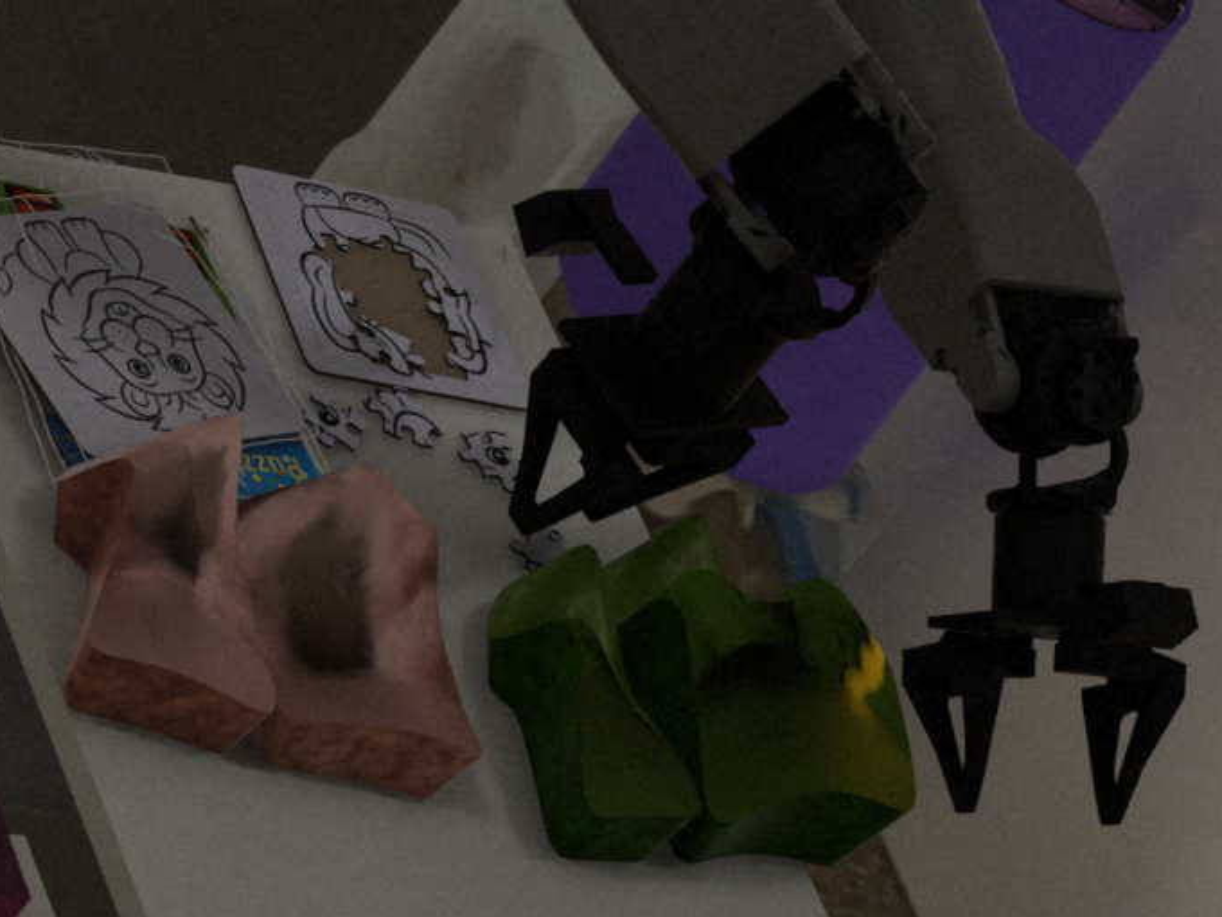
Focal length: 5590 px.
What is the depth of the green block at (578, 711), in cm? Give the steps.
Physical size ~ 14.1 cm
Edges: (523, 577), (641, 861)
Size in the image = sqrt((641 - 523)**2 + (861 - 577)**2) = 308 px
Distance from the camera = focal length * physical size / size in the image = 5590 * 14.1 / 308 = 255.9 cm
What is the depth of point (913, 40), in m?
2.966
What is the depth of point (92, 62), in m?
3.003
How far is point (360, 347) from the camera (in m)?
2.548
